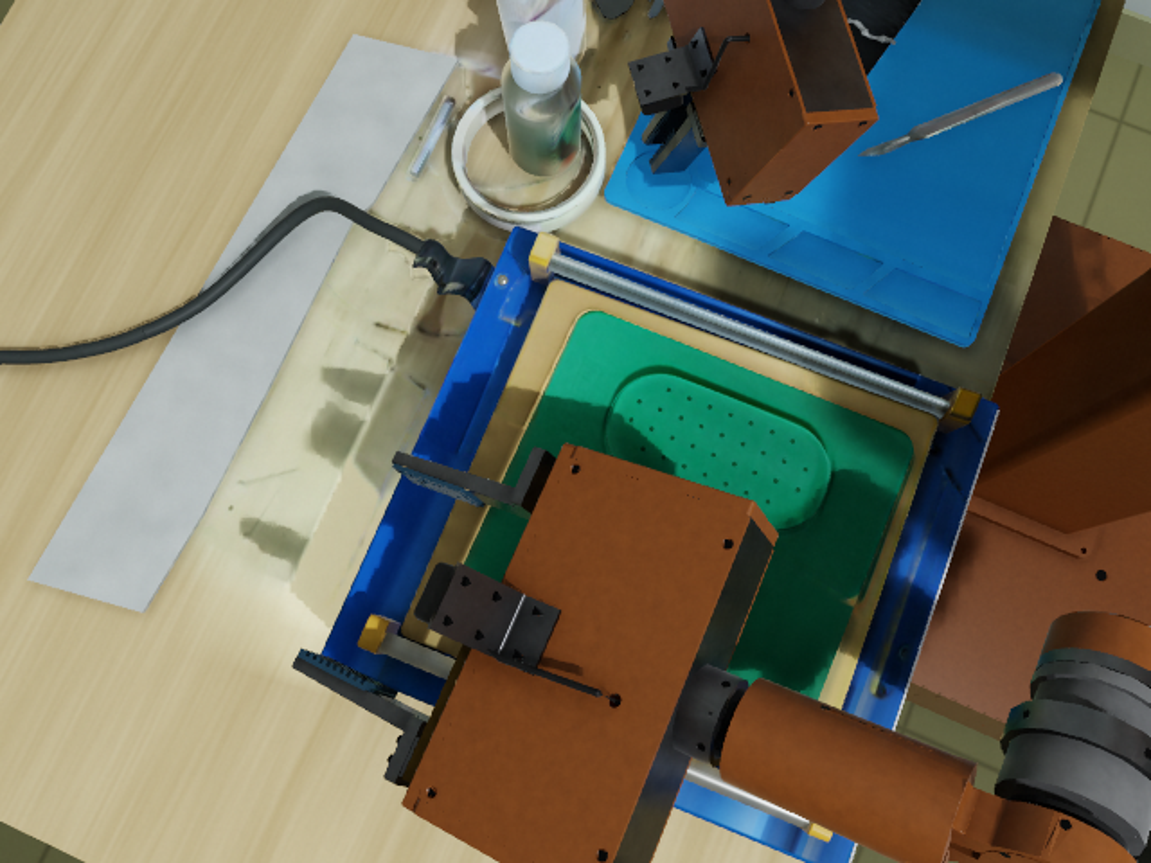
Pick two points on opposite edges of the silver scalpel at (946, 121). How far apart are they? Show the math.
Physical span ≈ 15.1 cm
Endpoints: (859, 156), (1060, 77)
Span in the image = √((1060 - 859)² + (156 - 77)²) = 216 px
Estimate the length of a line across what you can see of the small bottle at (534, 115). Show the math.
Physical span ≈ 4.6 cm
Endpoints: (505, 115), (580, 115)
Span in the image = 580 - 505 = 75 px
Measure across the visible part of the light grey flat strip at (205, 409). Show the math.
Physical span ≈ 7.5 cm
Endpoints: (149, 376), (246, 434)
Span in the image = √((246 - 149)² + (434 - 376)²) = 113 px
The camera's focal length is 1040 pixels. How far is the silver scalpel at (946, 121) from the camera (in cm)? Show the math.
Depth = focal length · physical span / span in the image = 1040 · 15.1 / 216 = 72.7 cm
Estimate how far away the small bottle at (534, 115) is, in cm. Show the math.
Depth = focal length · physical span / span in the image = 1040 · 4.6 / 75 = 63.8 cm
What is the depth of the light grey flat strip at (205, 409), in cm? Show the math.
Depth = focal length · physical span / span in the image = 1040 · 7.5 / 113 = 69.0 cm
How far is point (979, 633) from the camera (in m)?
1.101
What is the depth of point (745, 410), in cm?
53.3
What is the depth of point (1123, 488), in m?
0.922
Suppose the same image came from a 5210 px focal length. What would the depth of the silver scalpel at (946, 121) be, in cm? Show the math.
Depth = focal length · physical span / span in the image = 5210 · 15.1 / 216 = 364.2 cm
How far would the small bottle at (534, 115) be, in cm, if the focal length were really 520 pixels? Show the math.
Depth = focal length · physical span / span in the image = 520 · 4.6 / 75 = 31.9 cm
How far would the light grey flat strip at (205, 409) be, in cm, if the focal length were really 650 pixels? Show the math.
Depth = focal length · physical span / span in the image = 650 · 7.5 / 113 = 43.1 cm
